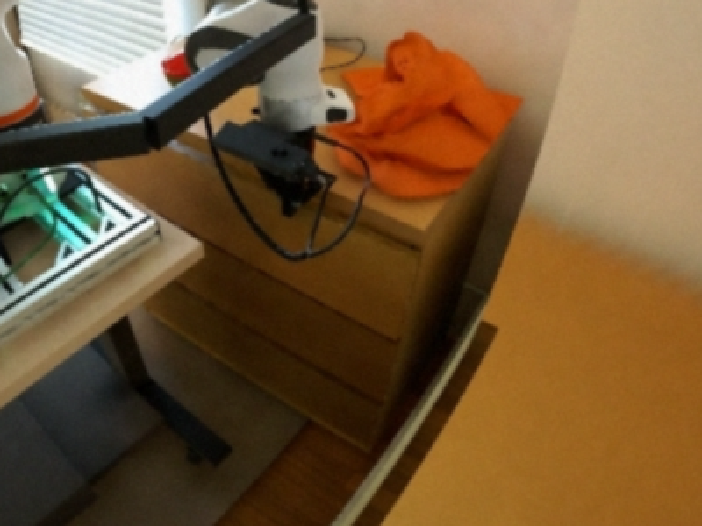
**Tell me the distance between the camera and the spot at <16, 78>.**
It's about 0.606 m away.

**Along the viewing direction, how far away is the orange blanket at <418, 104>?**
The camera is 0.862 m from the orange blanket at <418, 104>.

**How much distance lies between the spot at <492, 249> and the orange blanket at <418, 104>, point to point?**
Straight line: 0.623 m.

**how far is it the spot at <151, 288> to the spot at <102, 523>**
I get 0.795 m.

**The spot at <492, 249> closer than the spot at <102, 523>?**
nope

